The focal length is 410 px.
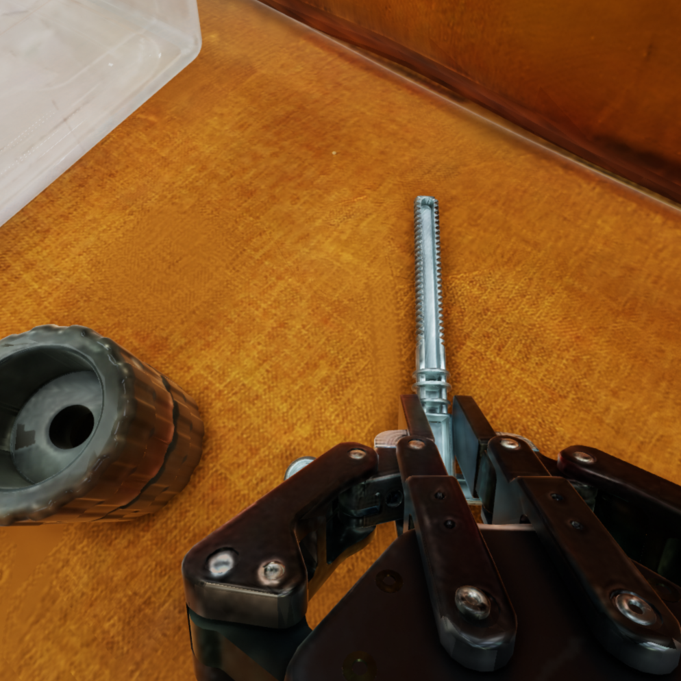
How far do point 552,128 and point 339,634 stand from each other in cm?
29.2

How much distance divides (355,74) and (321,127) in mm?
61

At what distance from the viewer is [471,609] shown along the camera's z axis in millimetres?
62

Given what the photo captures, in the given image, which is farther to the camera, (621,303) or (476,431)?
(621,303)

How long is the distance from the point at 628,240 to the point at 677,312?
0.045 m

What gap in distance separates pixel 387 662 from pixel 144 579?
134 millimetres

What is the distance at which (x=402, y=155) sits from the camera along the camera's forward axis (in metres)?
0.244

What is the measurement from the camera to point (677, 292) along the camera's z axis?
0.204m

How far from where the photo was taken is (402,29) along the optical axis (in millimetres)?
255

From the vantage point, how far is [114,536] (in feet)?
0.540

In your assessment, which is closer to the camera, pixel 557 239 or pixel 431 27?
pixel 557 239

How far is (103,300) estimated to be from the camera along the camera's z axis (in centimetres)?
20.6

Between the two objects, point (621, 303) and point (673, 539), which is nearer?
point (673, 539)

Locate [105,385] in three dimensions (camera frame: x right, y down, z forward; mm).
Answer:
(-70, 13, 123)

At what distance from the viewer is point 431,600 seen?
0.233ft

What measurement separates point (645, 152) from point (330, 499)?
0.813 feet

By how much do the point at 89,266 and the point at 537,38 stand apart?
0.258 m

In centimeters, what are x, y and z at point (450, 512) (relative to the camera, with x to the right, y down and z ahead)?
(2.3, 3.6, 8.5)

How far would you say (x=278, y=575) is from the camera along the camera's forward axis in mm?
75

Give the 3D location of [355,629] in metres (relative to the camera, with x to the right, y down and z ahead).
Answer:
(0.002, 0.047, 0.068)

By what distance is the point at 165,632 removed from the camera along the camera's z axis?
0.152m

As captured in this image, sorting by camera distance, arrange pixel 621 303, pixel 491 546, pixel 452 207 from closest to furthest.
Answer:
pixel 491 546 → pixel 621 303 → pixel 452 207

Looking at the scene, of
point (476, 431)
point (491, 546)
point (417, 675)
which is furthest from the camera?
point (476, 431)
